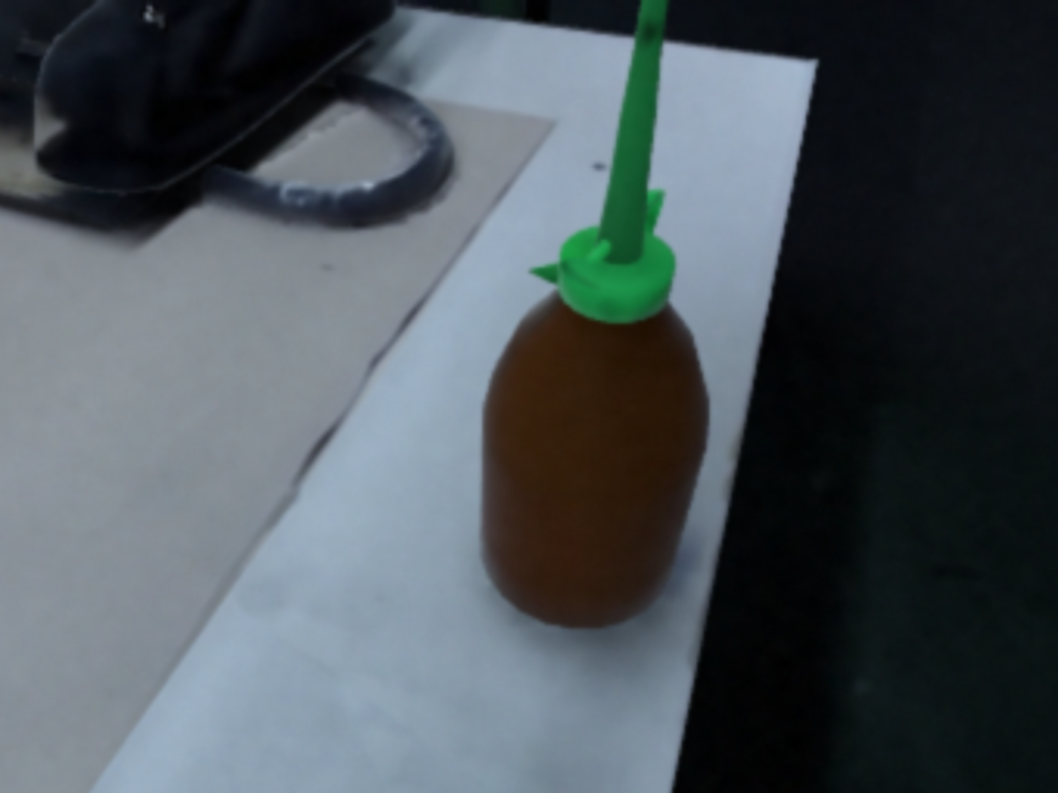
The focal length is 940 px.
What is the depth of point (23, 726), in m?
0.263
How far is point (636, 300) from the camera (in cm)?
21.1
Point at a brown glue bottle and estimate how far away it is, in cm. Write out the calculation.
Position in the image: (617, 427)
Opposite edges: (482, 450), (699, 474)
Size in the image = √((699 − 482)² + (474 − 450)²) = 218 px
Real size ≈ 5.7 cm
Depth = focal length × real size ÷ size in the image = 940 × 5.7 ÷ 218 = 24.6 cm
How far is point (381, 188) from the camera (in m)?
0.417
